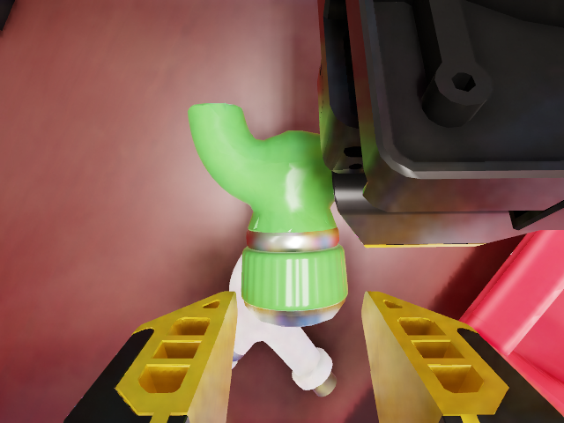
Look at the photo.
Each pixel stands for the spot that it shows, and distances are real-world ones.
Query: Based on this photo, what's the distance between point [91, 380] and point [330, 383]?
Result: Approximately 6.6 inches
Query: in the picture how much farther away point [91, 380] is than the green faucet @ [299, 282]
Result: Approximately 5.3 inches
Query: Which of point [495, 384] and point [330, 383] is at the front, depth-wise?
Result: Point [495, 384]
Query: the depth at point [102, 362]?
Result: Approximately 10.0 inches
